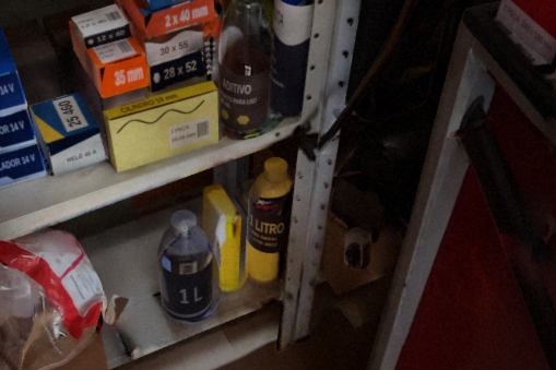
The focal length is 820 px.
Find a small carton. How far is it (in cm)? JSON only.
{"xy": [98, 28], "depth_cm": 96.5}
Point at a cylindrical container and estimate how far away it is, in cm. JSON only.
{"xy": [179, 270], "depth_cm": 127.3}
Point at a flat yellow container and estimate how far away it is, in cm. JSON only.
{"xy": [216, 212], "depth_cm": 128.8}
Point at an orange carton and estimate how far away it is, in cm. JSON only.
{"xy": [118, 59], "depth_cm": 95.7}
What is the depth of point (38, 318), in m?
1.04
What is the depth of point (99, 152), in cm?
105.6
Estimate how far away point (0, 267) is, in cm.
104.5
